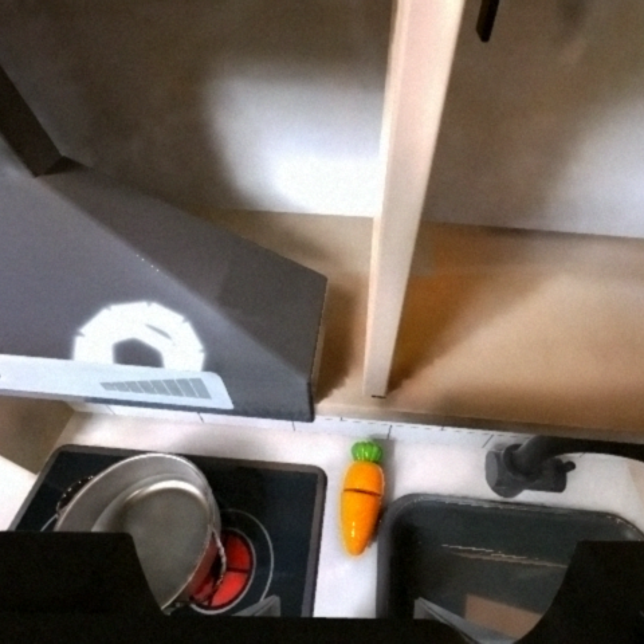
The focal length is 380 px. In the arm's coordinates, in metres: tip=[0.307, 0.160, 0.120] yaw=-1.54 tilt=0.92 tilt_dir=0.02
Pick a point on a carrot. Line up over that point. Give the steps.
Carrot: at (358, 507)
Going straight down, the gripper lands at: (341, 622)
Offset right in the image ≈ 0.012 m
Offset up in the image ≈ 0.076 m
Image right, in the arm's axes = (cos(yaw), sin(yaw)) = (cos(-1.54), sin(-1.54)) = (0.031, -1.000)
Image up, in the arm's axes = (-sin(yaw), cos(yaw)) = (1.000, 0.031)
Move = offset right × image right + offset up × image up = 0.012 × (0.031, -1.000) + 0.076 × (1.000, 0.031) = (0.076, -0.010) m
New position = tip + move = (0.307, 0.160) + (0.076, -0.010) = (0.383, 0.150) m
Distance to move = √(0.076² + (-0.010)²) = 0.077 m
Already lined up (within 0.02 m)? 0.077 ≥ 0.02, so no
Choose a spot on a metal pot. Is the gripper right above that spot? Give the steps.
Metal pot: at (118, 502)
Going straight down, the gripper lands at: (341, 622)
Offset right in the image ≈ -0.205 m
Offset up in the image ≈ 0.081 m
Image right, in the arm's axes = (cos(yaw), sin(yaw)) = (cos(-1.54), sin(-1.54)) = (0.031, -1.000)
Image up, in the arm's axes = (-sin(yaw), cos(yaw)) = (1.000, 0.031)
Move = offset right × image right + offset up × image up = -0.205 × (0.031, -1.000) + 0.081 × (1.000, 0.031) = (0.075, 0.208) m
New position = tip + move = (0.307, 0.160) + (0.075, 0.208) = (0.382, 0.368) m
Distance to move = √(0.075² + 0.208²) = 0.221 m
Lined up (within 0.02 m)? 0.221 ≥ 0.02, so no
